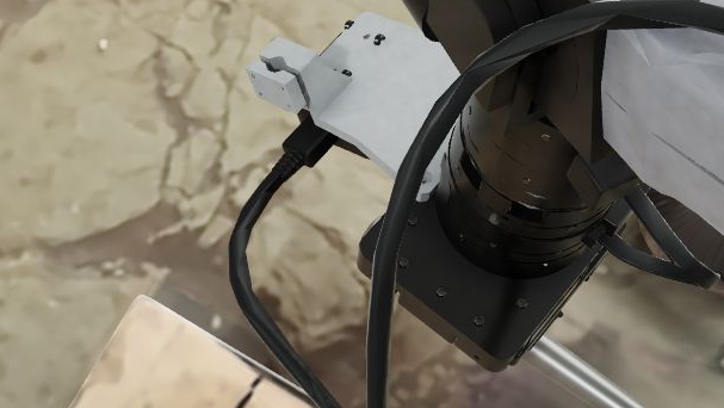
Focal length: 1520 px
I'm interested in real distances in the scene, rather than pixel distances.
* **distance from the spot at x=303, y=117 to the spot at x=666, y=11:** 25.4 centimeters
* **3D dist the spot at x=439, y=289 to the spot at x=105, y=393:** 15.9 centimeters
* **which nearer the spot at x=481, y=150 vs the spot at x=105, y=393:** The spot at x=481, y=150
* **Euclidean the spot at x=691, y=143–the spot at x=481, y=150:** 12.6 centimeters
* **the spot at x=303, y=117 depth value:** 56.5 centimeters
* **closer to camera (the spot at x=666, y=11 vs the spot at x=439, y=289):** The spot at x=666, y=11
